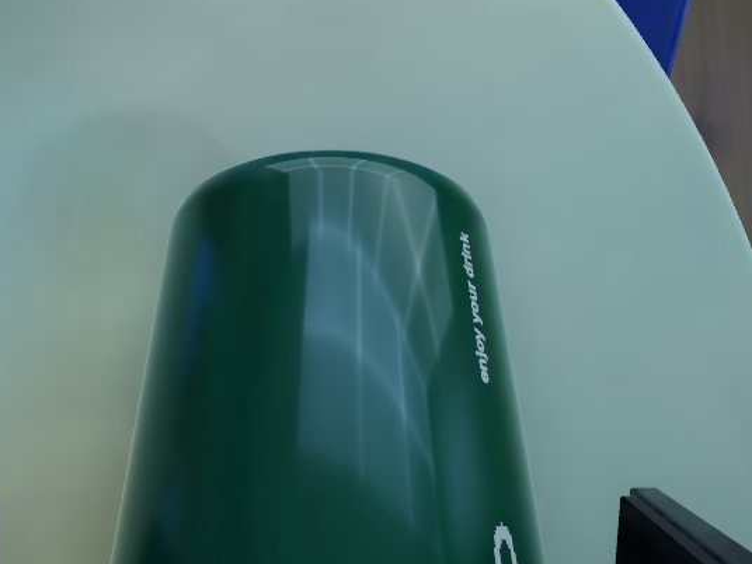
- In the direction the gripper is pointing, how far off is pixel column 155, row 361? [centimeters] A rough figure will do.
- 1 centimeter ahead.
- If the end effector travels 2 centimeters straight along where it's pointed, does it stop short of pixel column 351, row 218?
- no
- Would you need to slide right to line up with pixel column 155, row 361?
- no
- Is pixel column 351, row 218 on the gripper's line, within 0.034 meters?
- no
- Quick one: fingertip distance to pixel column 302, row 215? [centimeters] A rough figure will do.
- It's 5 centimeters.
